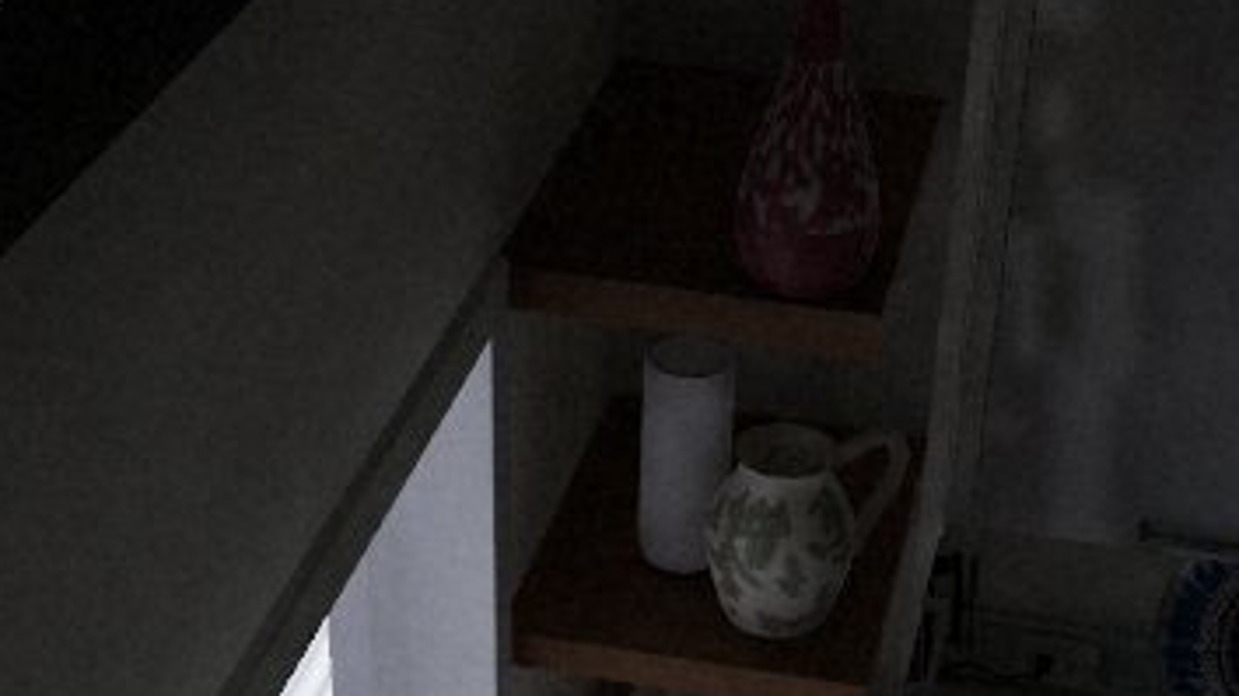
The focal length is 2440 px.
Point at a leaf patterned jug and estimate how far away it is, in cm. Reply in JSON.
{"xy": [799, 547], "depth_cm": 208.7}
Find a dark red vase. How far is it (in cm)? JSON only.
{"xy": [827, 211], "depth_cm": 185.7}
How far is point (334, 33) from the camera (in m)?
1.477
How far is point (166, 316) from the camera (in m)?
1.287
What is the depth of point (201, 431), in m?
1.364
